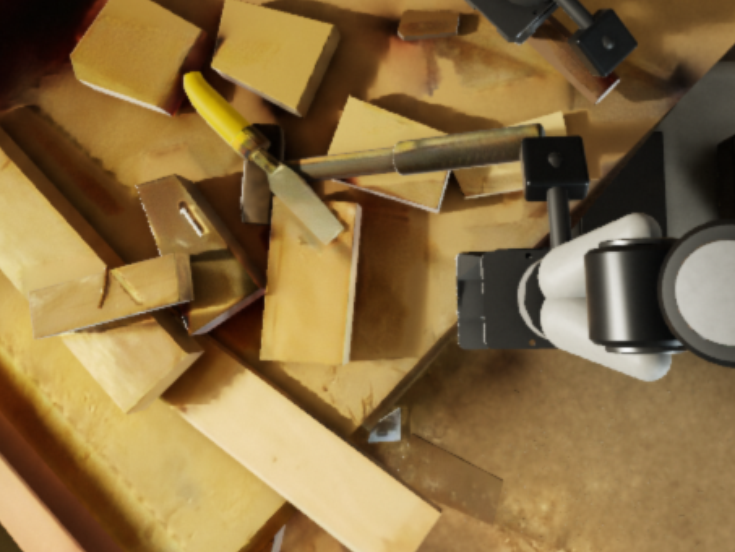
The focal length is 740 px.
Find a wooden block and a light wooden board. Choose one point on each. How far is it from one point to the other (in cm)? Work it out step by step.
Wooden block: pixel (307, 323), depth ≈ 67.9 cm
Light wooden board: pixel (354, 476), depth ≈ 68.3 cm
Offset in the image plane ≈ 14.8 cm
Depth offset = 68.3 − 67.9 = 0.4 cm
Distance = √(offset in the image plane² + depth offset²) = √(14.8² + 0.4²) = 14.8 cm
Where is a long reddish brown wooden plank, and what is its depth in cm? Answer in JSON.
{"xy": [60, 536], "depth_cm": 66.5}
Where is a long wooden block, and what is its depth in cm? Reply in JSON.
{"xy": [15, 203], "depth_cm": 71.1}
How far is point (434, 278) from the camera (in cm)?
72.0
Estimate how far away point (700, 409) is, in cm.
142.4
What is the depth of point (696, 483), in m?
1.406
